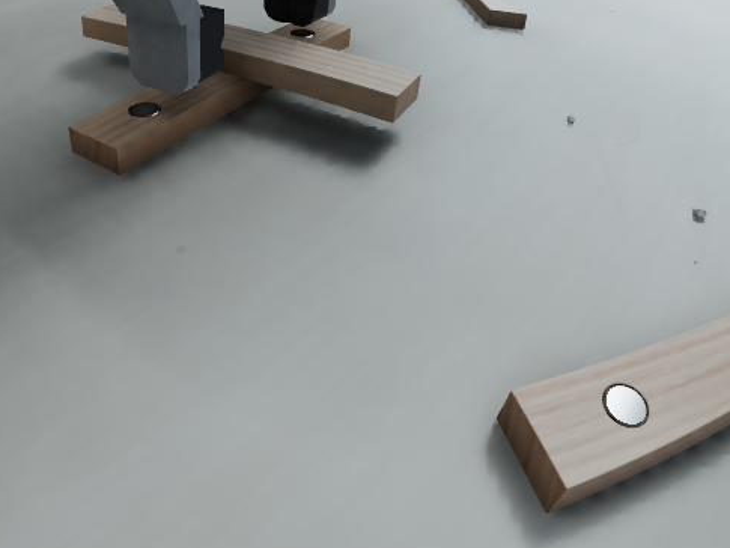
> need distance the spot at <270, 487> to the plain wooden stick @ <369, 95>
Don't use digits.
Ninety-four millimetres.
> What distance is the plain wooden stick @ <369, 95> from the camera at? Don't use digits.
One hundred thirty-nine millimetres.
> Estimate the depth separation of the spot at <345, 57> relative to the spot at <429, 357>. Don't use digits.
Fifty-two millimetres.
